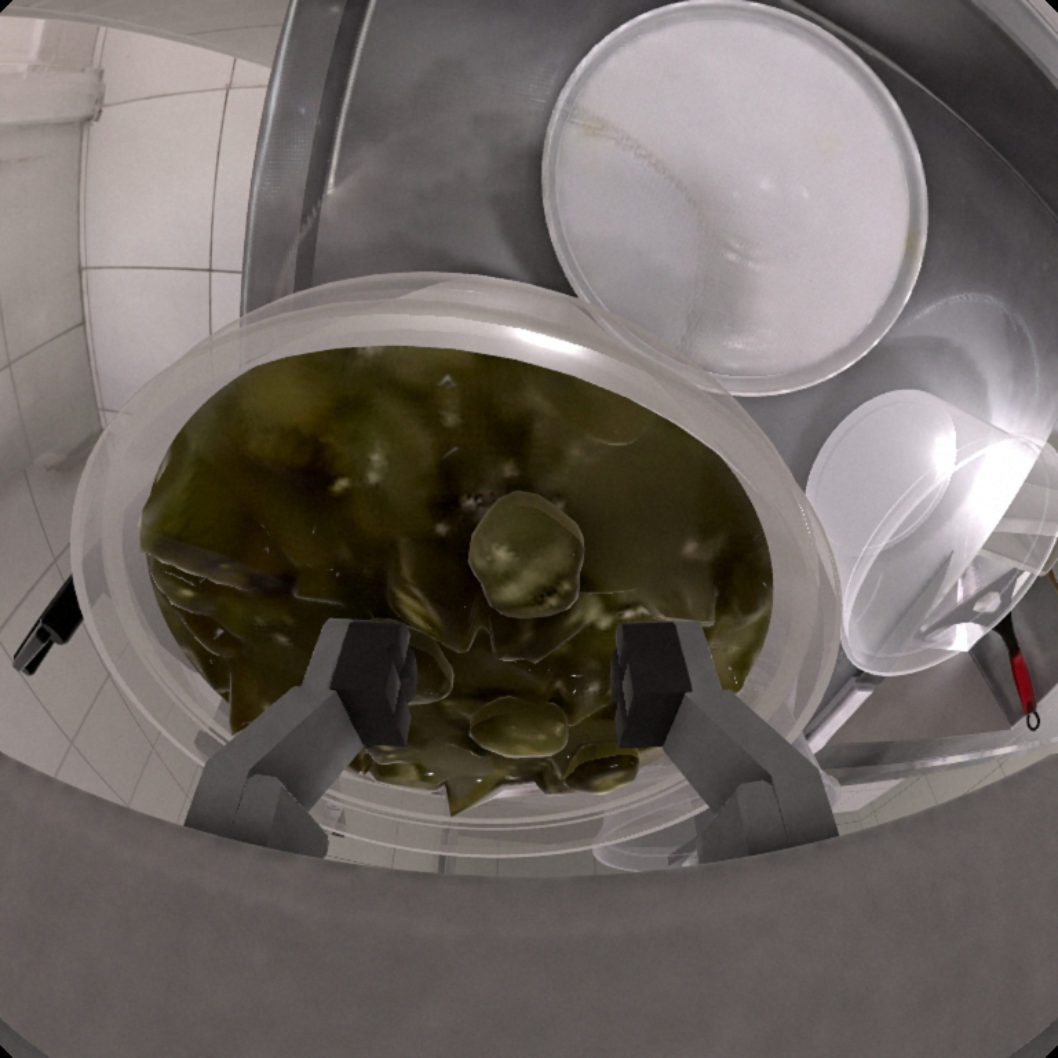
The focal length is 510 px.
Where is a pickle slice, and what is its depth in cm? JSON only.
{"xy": [537, 559], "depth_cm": 9.8}
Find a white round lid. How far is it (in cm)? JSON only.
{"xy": [732, 210], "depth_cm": 17.8}
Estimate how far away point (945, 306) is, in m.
0.197
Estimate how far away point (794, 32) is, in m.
0.124
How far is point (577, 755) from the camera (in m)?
0.157
